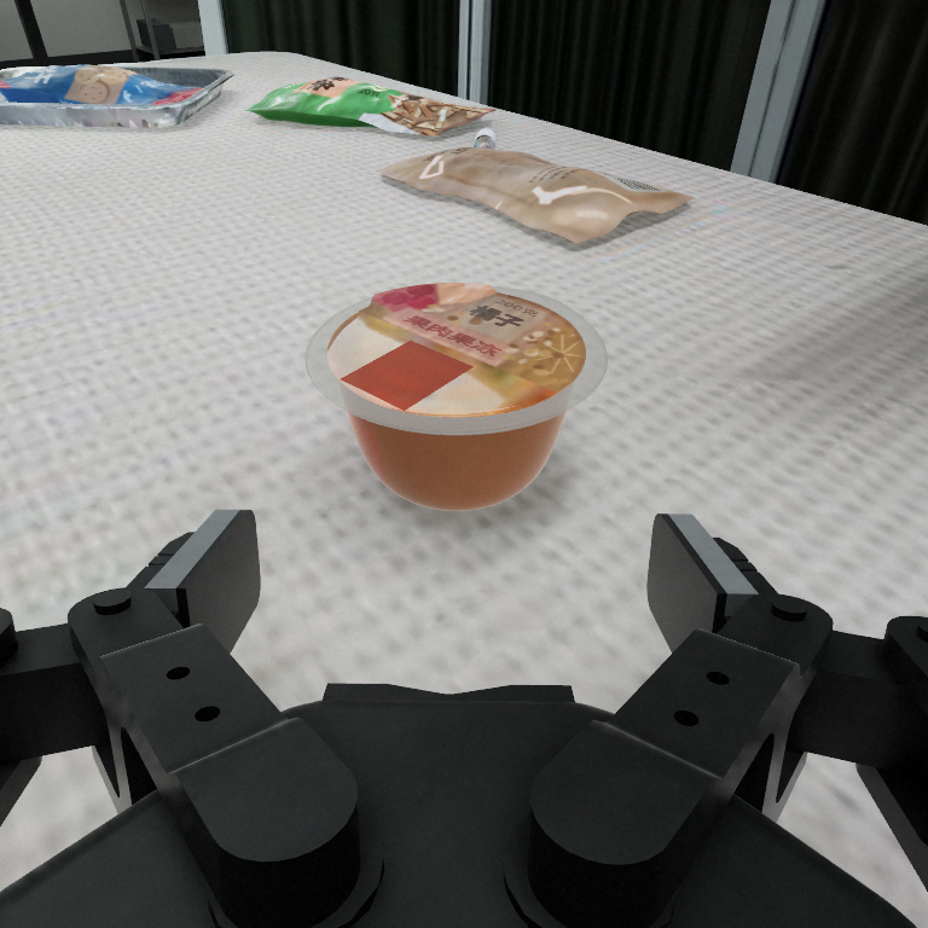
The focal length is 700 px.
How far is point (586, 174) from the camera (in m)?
0.415
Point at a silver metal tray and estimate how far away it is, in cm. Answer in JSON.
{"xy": [181, 112], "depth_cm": 60.0}
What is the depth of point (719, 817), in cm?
6.7
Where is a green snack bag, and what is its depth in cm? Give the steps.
Pixel: (277, 105)
Endpoints: (267, 95), (482, 116)
Span in the image = sqrt((482 - 267)**2 + (116 - 95)**2) = 216 px
Actual span ~ 19.2 cm
Distance from the camera = focal length * actual span / span in the image = 700 * 19.2 / 216 = 62.2 cm
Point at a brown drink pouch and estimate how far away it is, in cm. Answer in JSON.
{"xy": [510, 191], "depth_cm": 42.8}
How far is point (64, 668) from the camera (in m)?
0.097
